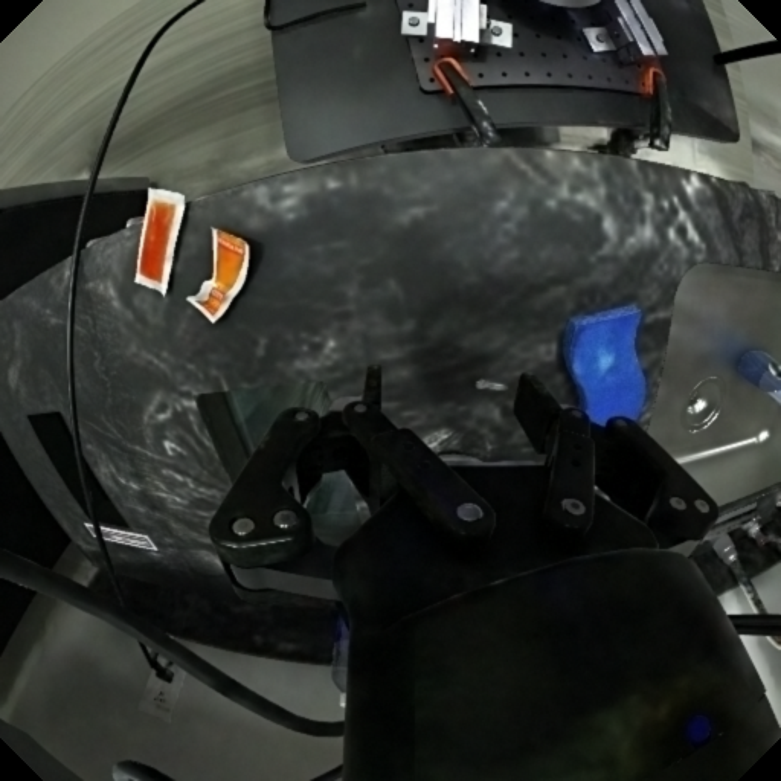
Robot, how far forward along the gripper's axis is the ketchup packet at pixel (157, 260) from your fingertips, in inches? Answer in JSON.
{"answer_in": 5.0}
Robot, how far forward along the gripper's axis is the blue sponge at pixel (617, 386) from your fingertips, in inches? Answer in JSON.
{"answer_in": 3.7}
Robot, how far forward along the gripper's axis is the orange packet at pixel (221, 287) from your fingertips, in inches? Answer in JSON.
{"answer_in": 4.8}
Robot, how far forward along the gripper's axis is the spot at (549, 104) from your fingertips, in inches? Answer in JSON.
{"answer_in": 9.0}
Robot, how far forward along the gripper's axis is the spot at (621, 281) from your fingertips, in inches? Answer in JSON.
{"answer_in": 4.5}
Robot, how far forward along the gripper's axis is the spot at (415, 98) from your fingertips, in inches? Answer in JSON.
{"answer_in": 9.3}
